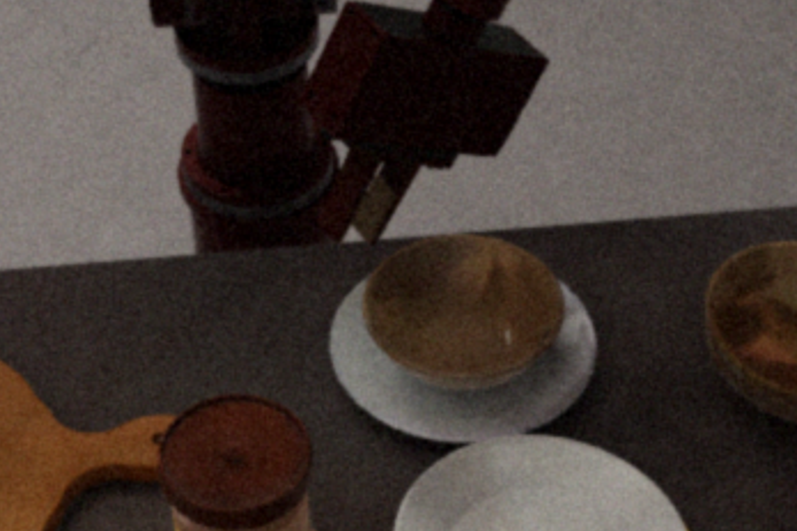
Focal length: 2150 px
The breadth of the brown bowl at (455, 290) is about 13 centimeters.
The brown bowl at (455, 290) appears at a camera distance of 147 centimeters.
